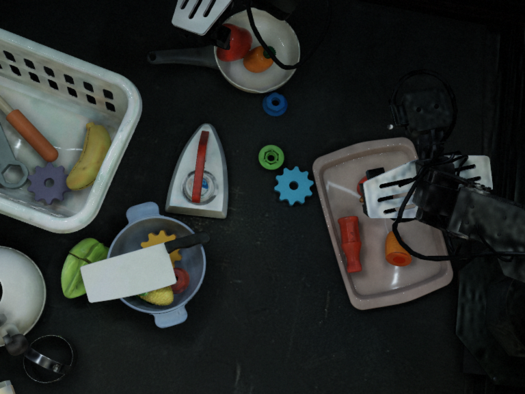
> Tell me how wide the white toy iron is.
Approx. 6.8 cm
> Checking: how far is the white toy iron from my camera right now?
Approx. 95.6 cm
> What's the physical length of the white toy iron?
Approx. 12.3 cm
